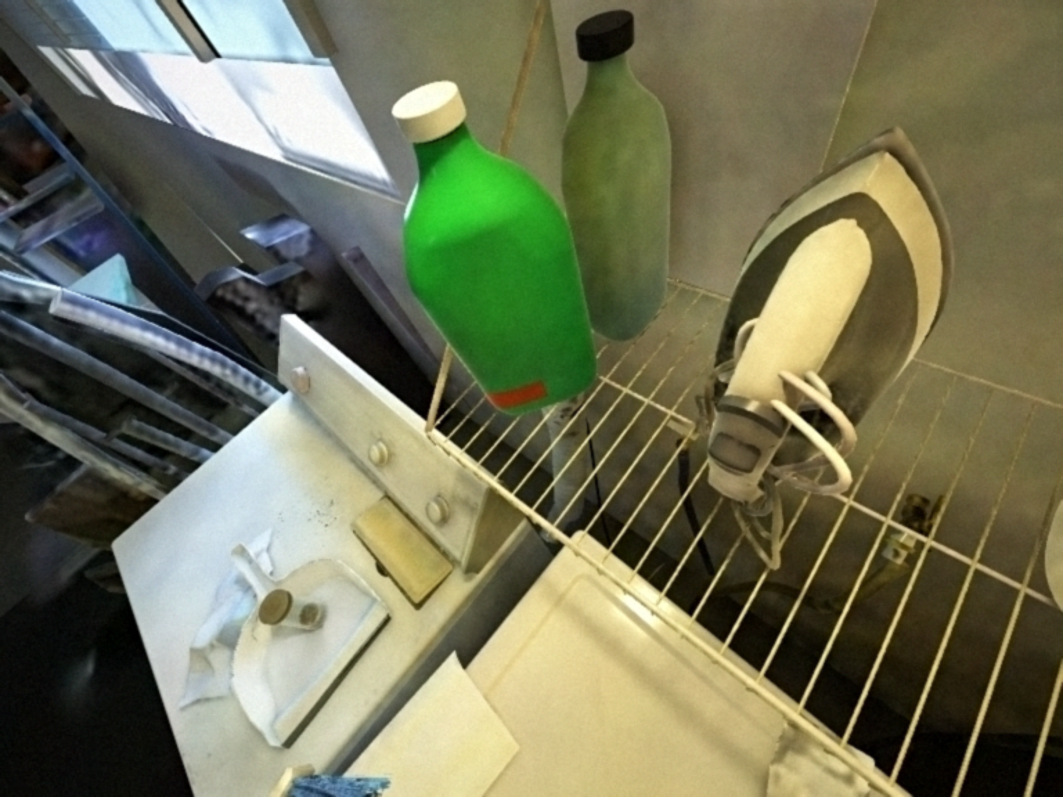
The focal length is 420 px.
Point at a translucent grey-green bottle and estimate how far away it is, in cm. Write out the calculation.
Position in the image: (629, 264)
Opposite edges: (615, 57), (615, 341)
Apparent span = 341 - 57 = 284 px
Actual span ≈ 23.6 cm
Depth = focal length × actual span / apparent span = 420 × 23.6 / 284 = 34.9 cm
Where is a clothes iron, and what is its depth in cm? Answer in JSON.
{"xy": [839, 282], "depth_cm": 17.3}
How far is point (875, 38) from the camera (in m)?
0.246
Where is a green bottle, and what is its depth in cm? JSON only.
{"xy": [471, 224], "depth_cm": 24.9}
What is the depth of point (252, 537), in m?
0.881
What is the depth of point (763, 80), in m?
0.293
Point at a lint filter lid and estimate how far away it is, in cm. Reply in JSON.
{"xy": [404, 544], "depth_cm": 77.2}
